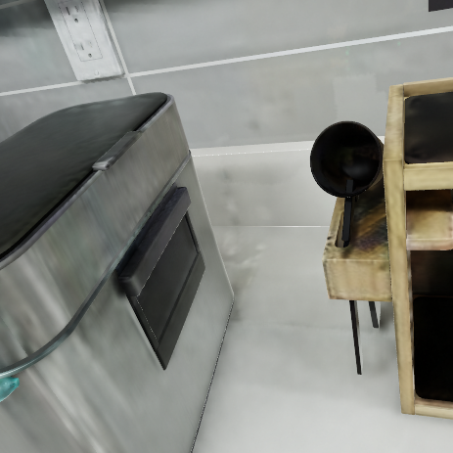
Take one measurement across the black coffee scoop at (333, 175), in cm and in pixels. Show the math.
Real size ≈ 3.8 cm
Edges: (310, 164), (364, 191)
Apparent size = √((364 - 310)² + (191 - 164)²) = 60 px
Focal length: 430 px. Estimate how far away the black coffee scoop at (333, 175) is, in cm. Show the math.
Depth = focal length × real size / apparent size = 430 × 3.8 / 60 = 27.2 cm
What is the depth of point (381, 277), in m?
0.24
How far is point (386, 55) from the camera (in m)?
0.42
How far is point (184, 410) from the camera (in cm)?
30.4
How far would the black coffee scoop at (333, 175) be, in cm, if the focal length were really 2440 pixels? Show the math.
Depth = focal length × real size / apparent size = 2440 × 3.8 / 60 = 154.5 cm
